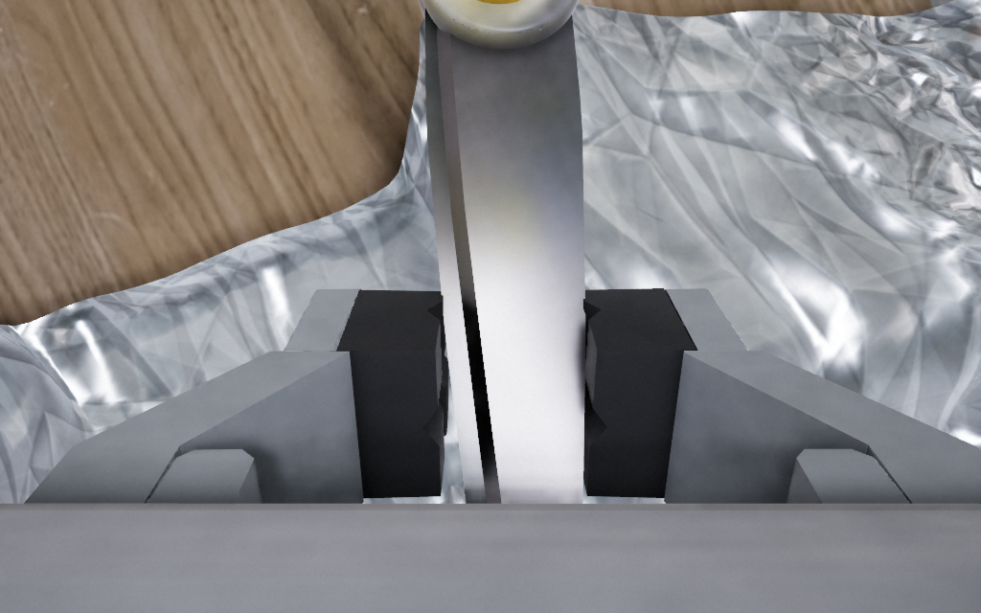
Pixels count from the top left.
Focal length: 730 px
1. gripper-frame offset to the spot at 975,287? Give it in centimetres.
right 15.2 / down 5.4 / forward 13.4
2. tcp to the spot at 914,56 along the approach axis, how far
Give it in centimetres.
18.8
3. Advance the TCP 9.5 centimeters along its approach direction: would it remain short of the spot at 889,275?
yes
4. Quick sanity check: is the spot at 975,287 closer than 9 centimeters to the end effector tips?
no
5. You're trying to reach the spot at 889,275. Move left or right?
right
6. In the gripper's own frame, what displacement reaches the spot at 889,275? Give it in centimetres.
right 12.6 / down 5.0 / forward 13.6
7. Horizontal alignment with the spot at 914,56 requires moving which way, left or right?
right
